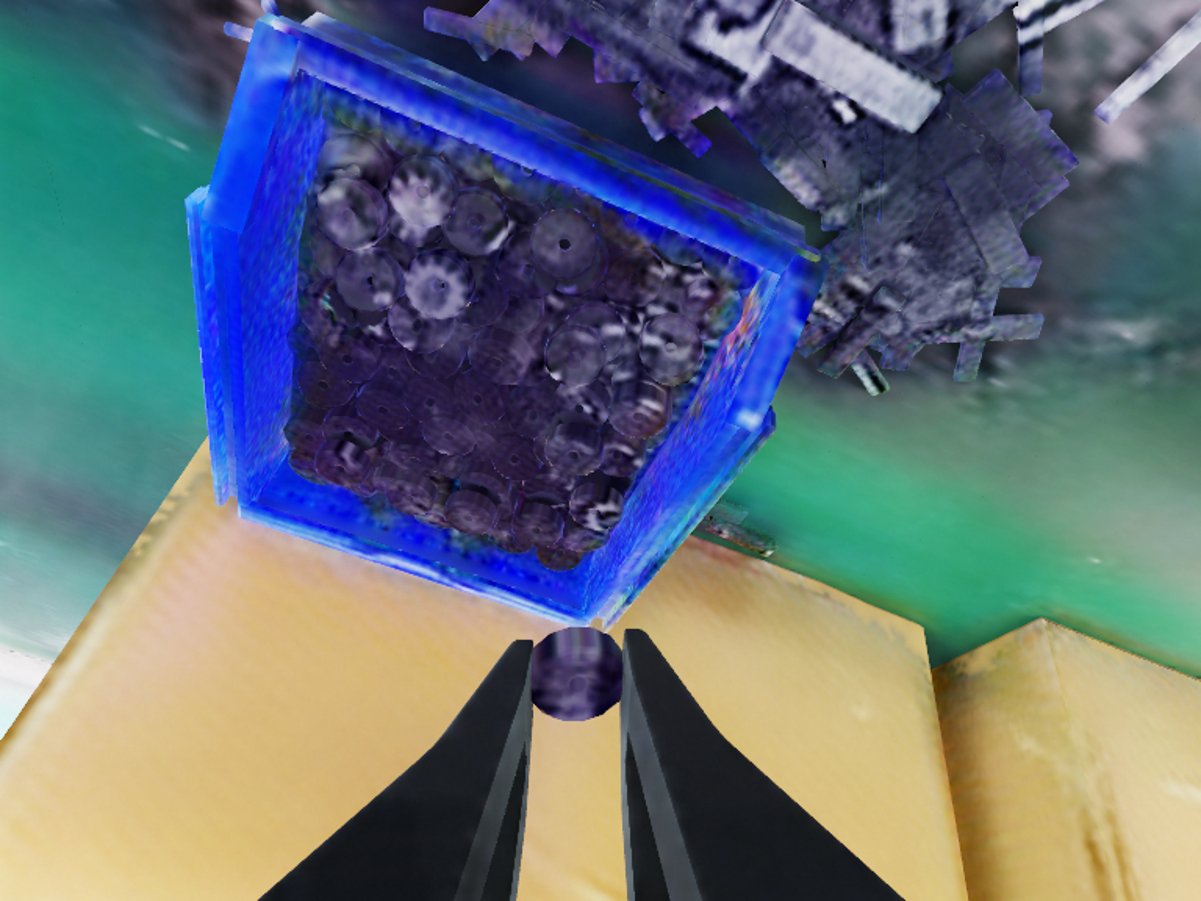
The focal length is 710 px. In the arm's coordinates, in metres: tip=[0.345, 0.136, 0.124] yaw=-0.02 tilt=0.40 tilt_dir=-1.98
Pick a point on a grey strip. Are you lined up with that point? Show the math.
Grey strip: pixel (871, 89)
Spot straight below the gripper: (640, 342)
Offset right in the image ≈ 0.041 m
Offset up in the image ≈ 0.050 m
Image right, in the arm's axes = (cos(yaw), sin(yaw)) = (cos(-0.02), sin(-0.02)) = (1.000, -0.020)
Image up, in the arm's axes = (-sin(yaw), cos(yaw)) = (0.020, 1.000)
Move = offset right × image right + offset up × image up = 0.041 × (1.000, -0.020) + 0.050 × (0.020, 1.000) = (0.042, 0.049) m
Target = tip + move = (0.345, 0.136) + (0.042, 0.049) = (0.387, 0.185) m
Distance to move = √(0.042² + 0.049²) = 0.065 m
Lined up (within 0.02 m)? 0.065 ≥ 0.02, so no
